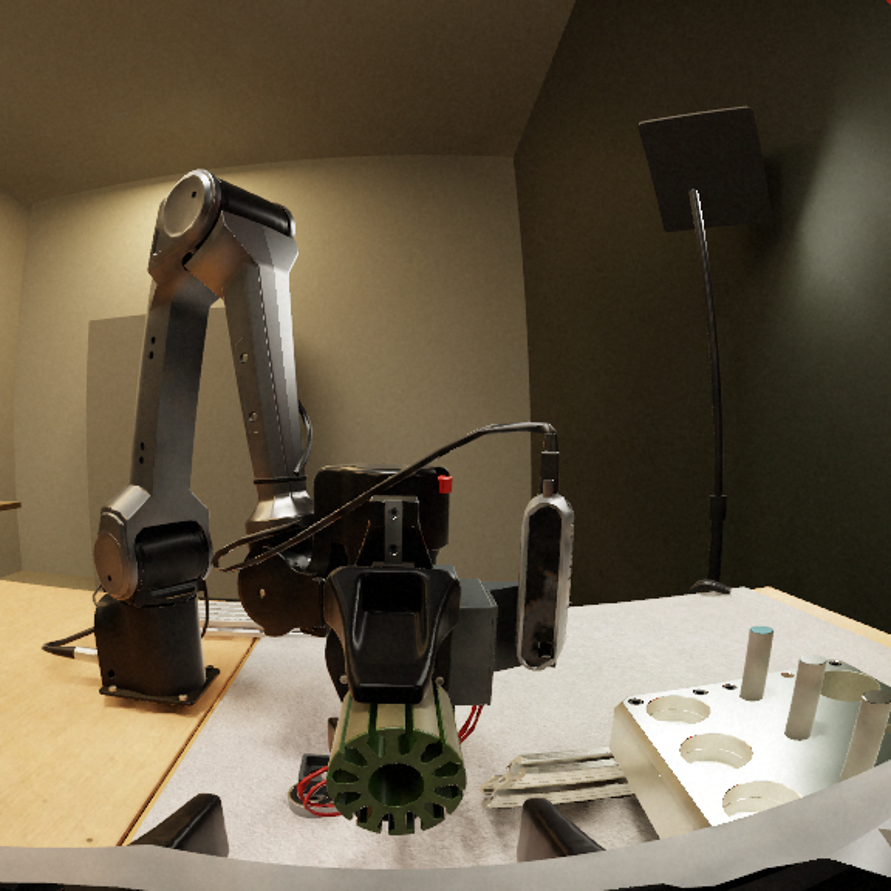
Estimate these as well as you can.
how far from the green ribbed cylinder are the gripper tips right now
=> 42 mm
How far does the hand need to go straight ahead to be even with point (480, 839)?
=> 140 mm
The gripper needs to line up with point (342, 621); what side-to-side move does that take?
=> 12 mm left
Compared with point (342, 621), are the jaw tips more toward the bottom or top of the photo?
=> bottom
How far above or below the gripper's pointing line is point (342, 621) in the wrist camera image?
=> 33 mm up
